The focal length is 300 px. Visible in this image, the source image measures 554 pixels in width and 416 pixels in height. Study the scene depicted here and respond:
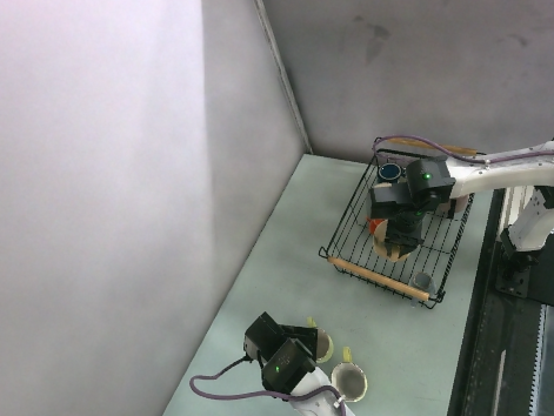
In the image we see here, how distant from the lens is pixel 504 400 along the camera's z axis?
2.302ft

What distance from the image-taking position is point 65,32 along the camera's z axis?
50.7 cm

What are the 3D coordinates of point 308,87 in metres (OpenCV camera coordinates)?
(0.110, -0.417, 1.043)

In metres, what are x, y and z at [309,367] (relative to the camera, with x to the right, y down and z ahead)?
(0.049, 0.237, 0.457)

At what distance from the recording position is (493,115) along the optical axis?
2.731ft

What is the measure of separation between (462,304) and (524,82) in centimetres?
58.7

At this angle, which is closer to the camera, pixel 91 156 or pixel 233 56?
pixel 91 156

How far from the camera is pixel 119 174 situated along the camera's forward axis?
64.5 centimetres

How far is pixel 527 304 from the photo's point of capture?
78.0 centimetres

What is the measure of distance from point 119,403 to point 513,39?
1280mm

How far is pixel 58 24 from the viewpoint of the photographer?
1.630ft

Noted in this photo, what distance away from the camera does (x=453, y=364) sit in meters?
0.77

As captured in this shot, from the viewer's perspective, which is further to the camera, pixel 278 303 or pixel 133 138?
pixel 278 303

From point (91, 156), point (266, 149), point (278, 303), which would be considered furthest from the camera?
point (266, 149)

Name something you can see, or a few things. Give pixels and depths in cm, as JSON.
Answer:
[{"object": "black wire dish rack", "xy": [348, 267], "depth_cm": 77.9}, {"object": "light green cup", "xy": [354, 389], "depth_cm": 80.0}]

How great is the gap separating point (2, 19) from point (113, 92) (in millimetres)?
178

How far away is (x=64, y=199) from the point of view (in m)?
0.56

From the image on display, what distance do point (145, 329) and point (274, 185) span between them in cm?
65.9
